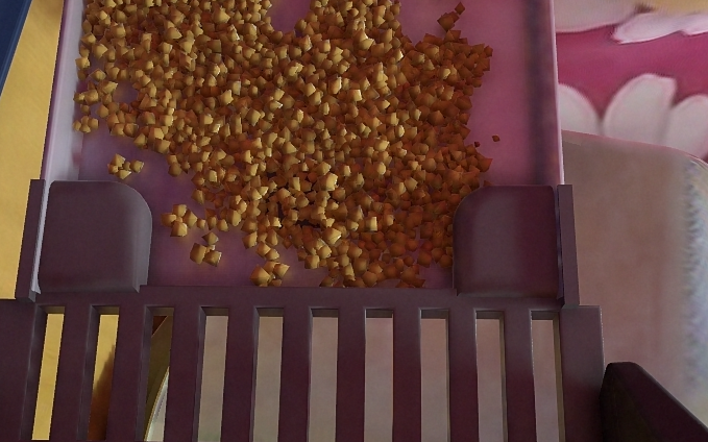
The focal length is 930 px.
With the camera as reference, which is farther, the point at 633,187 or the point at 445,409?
the point at 633,187

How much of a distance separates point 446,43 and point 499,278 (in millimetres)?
32

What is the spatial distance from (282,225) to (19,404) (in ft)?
0.114

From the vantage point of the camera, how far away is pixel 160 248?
10.8cm

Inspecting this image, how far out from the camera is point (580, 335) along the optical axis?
0.332 ft

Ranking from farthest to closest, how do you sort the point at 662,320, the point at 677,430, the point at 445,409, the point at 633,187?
the point at 633,187 > the point at 662,320 > the point at 445,409 > the point at 677,430

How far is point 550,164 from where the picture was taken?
0.355ft

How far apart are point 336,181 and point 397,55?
18mm

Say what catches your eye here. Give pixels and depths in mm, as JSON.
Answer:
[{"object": "crumbs", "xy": [409, 181], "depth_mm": 108}, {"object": "crumb tray", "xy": [79, 218], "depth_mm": 106}]

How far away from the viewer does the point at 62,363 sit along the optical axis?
10.1cm

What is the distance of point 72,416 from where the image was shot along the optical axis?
0.099 metres

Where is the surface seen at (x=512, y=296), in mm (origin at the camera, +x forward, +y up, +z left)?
(103, -8, -18)

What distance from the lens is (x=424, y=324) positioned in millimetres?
254

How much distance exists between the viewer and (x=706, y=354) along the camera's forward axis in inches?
9.67

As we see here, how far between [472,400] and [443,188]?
0.083 ft

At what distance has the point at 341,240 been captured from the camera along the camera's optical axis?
0.108 metres

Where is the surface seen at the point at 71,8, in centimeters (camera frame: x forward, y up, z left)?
(11.6, 2.6, 3.5)
